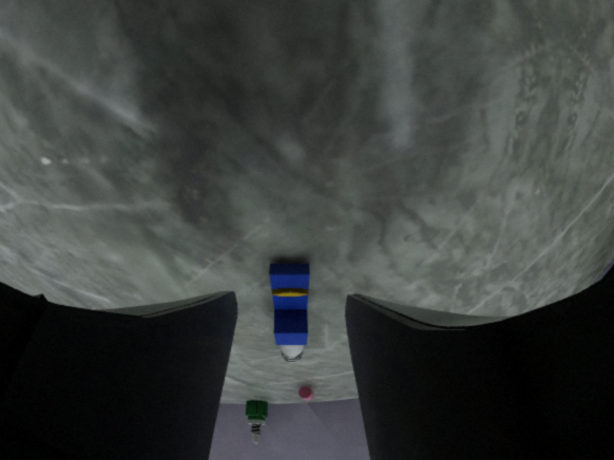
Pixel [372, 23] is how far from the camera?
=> Approx. 0.057 m
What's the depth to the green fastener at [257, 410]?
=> Approx. 0.338 m
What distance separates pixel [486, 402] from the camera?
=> Approx. 0.021 m
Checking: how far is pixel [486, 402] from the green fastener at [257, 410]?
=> Approx. 0.398 m
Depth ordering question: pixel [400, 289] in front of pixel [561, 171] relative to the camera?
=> No
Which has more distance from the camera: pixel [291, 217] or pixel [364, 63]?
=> Pixel [291, 217]
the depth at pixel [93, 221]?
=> Approx. 0.099 m
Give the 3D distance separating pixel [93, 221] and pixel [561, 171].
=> Approx. 0.196 m
